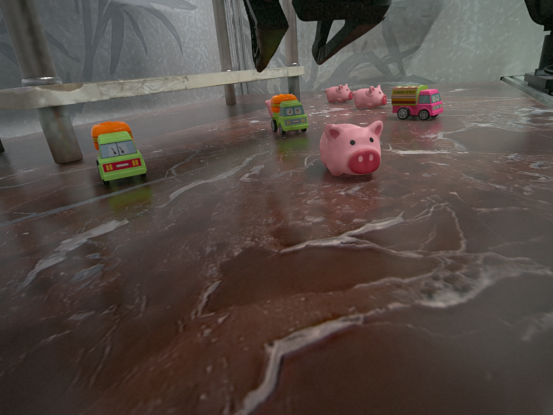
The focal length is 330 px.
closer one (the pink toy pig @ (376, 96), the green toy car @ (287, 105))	green toy car
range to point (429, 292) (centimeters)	9.4
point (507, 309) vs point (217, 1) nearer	point (507, 309)
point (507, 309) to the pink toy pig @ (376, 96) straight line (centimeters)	42.5
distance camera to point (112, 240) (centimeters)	14.3
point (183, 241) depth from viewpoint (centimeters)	13.6
